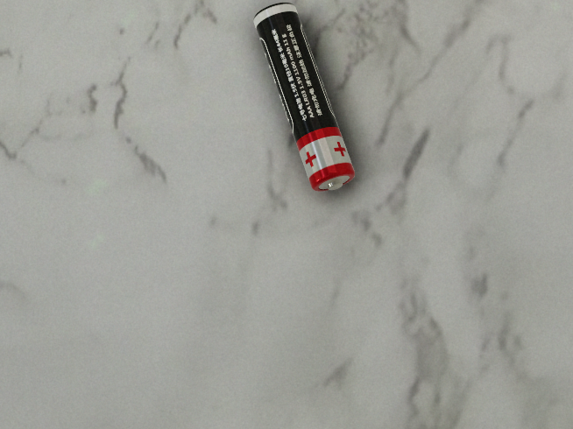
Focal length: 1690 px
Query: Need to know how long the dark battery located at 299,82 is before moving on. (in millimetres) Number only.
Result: 45
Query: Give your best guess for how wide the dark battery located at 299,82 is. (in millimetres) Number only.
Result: 10
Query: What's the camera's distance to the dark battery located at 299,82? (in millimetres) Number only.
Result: 377
